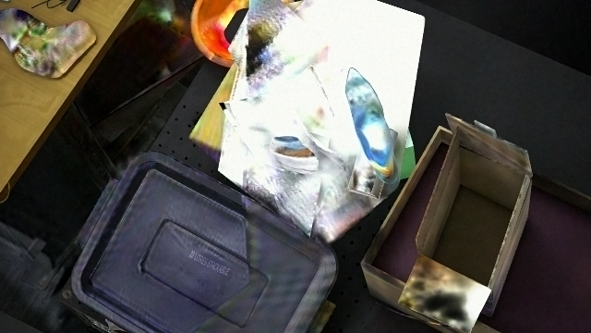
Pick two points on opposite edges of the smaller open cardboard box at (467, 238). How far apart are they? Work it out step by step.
Actual size ≈ 25.0 cm
Edge pixels: (446, 324), (495, 131)
Apparent size = √((495 - 446)² + (324 - 131)²) = 199 px
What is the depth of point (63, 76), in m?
2.17
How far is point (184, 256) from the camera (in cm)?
188.8
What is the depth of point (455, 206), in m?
1.79
